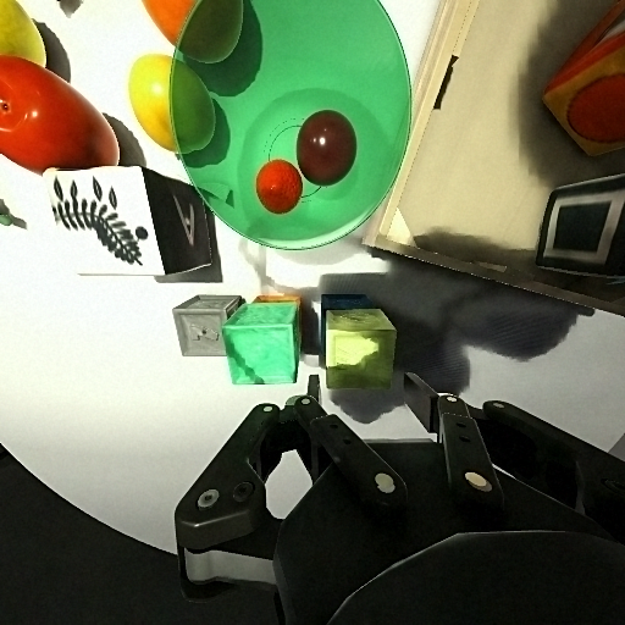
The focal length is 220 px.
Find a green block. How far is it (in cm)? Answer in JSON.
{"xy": [271, 353], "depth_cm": 17.3}
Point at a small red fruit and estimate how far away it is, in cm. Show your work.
Location: (287, 191)
Opposite edges: (261, 203), (296, 169)
Size in pixels = √((296 − 261)² + (203 − 169)²) = 49 px
True size ≈ 4.2 cm
Distance from the camera = focal length × true size / size in pixels = 220 × 4.2 / 49 = 18.9 cm
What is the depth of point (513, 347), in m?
0.289
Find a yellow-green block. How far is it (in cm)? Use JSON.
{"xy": [366, 338], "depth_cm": 17.0}
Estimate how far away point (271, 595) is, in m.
0.542
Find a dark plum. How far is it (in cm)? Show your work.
Location: (337, 147)
Opposite edges: (295, 148), (357, 148)
Size in pixels = 357 − 295 = 62 px
True size ≈ 5.1 cm
Distance from the camera = focal length × true size / size in pixels = 220 × 5.1 / 62 = 18.1 cm
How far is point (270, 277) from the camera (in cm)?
25.8
